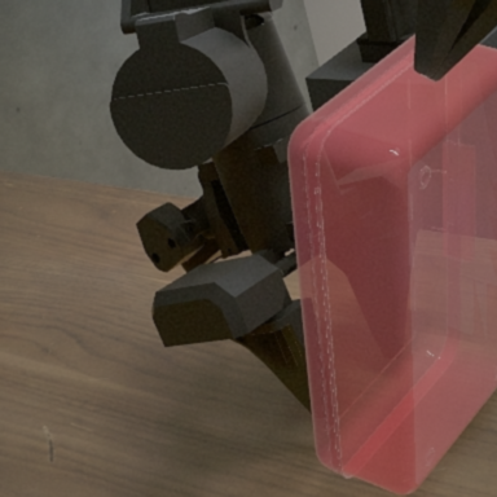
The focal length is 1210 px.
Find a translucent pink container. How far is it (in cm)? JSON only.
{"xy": [373, 209], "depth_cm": 50.1}
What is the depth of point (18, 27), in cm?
139.2
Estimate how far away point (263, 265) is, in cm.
58.7
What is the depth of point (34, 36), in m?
1.411
